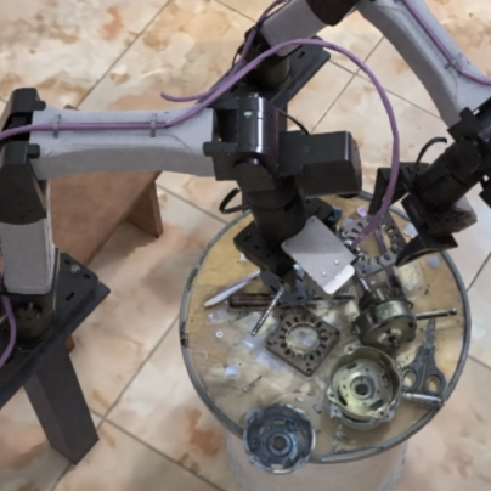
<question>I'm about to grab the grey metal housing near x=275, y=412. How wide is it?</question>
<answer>0.3 ft</answer>
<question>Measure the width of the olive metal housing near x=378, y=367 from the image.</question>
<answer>0.3 ft</answer>
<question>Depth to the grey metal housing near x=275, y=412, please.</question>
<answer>5.2 ft</answer>
